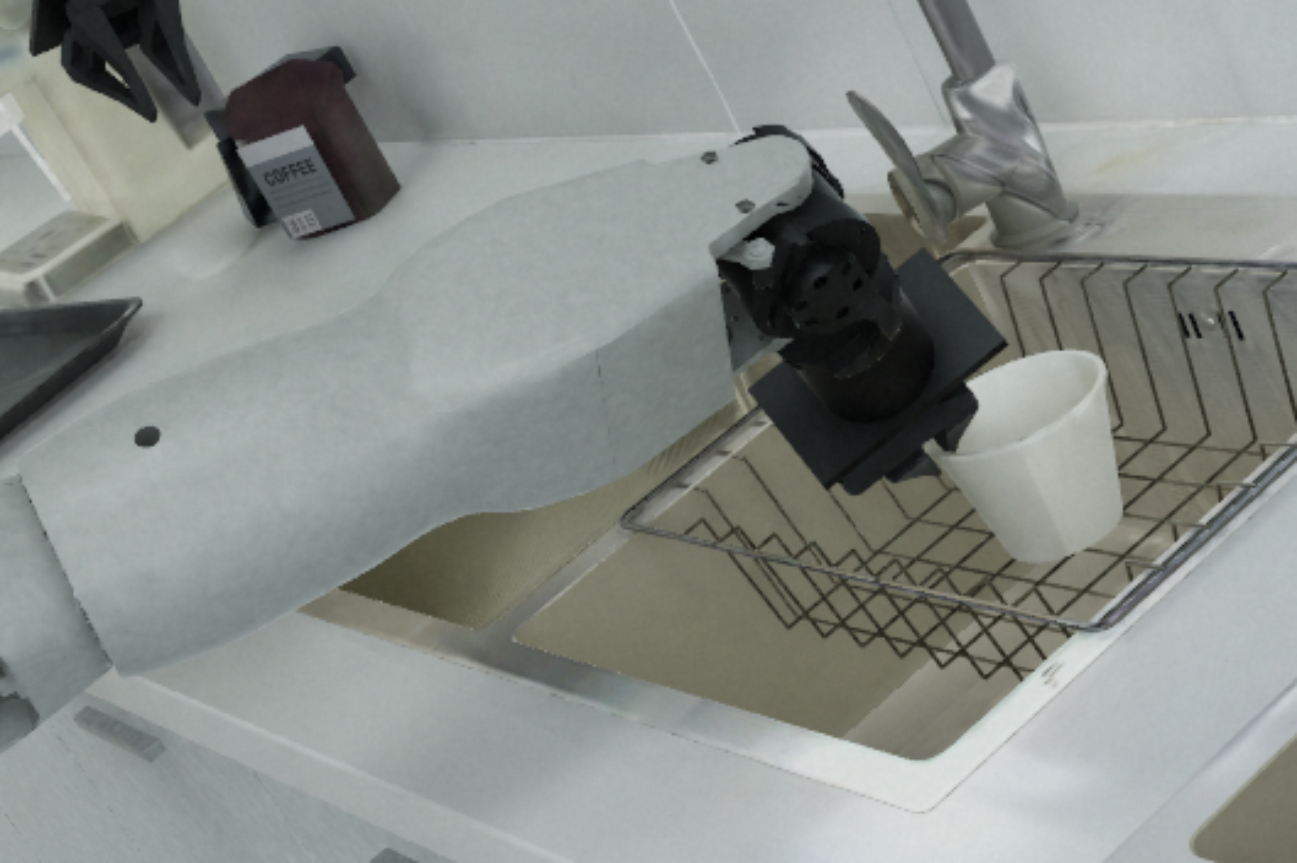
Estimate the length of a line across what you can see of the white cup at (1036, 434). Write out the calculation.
Physical size ≈ 10.1 cm
Opposite edges: (987, 373), (1112, 527)
Apparent size = √((1112 - 987)² + (527 - 373)²) = 198 px
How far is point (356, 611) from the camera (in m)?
1.430
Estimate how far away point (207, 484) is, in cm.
99.1
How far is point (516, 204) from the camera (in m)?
1.044
